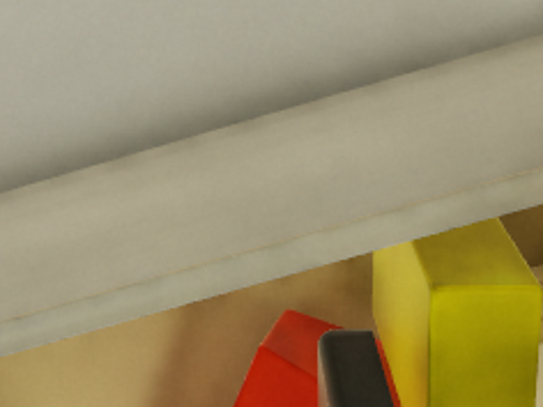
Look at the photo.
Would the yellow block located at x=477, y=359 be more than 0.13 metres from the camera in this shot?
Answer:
yes
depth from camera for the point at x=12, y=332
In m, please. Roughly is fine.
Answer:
0.16 metres
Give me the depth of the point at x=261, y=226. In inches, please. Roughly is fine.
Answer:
7 inches
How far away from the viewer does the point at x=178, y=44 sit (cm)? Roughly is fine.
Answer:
22 centimetres
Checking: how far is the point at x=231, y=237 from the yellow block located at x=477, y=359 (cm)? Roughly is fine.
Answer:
4 centimetres
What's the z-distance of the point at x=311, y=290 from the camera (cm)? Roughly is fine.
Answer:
23 centimetres
